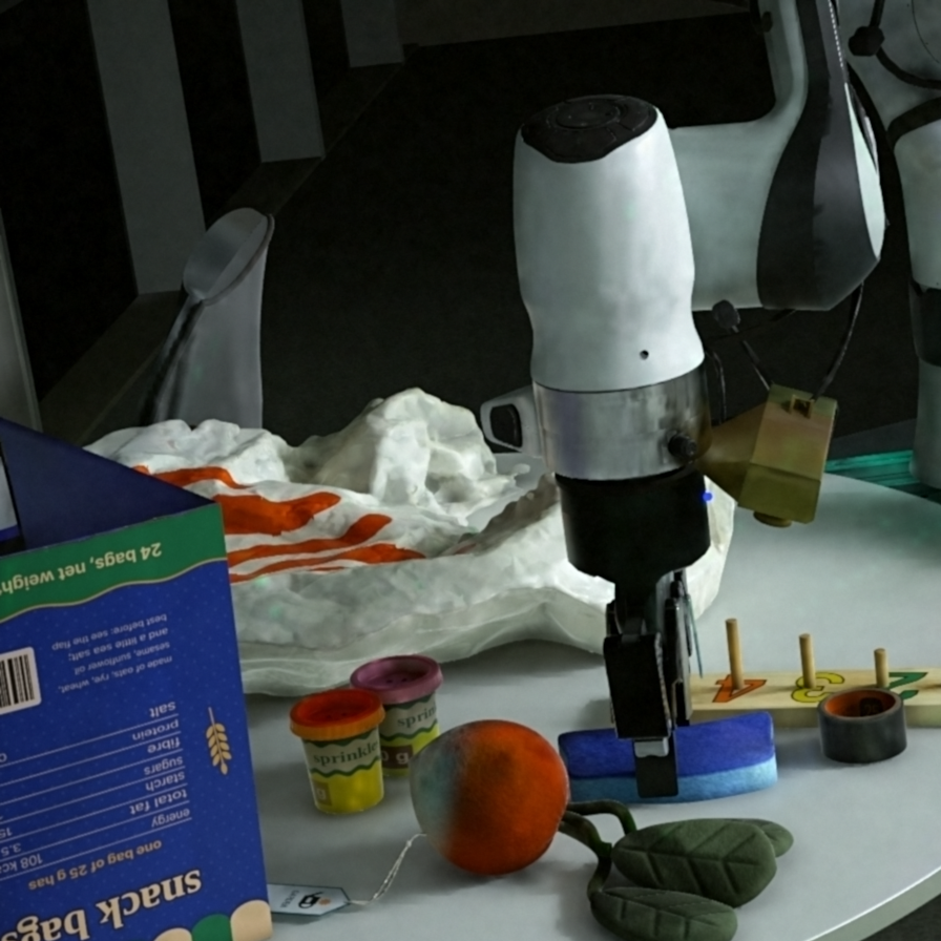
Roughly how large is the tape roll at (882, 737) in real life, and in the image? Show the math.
Real span ≈ 4.6 cm
Opposite edges: (819, 729), (905, 722)
Apparent span = √((905 − 819)² + (729 − 722)²) = 86 px
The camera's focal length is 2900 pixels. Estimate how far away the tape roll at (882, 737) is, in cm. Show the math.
Depth = focal length × real span / apparent span = 2900 × 4.6 / 86 = 155.1 cm
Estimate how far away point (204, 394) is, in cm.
342.8
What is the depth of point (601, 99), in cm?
144.5
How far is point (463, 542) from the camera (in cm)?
175.7
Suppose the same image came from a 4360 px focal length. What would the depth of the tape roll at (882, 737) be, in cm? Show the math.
Depth = focal length × real span / apparent span = 4360 × 4.6 / 86 = 233.2 cm
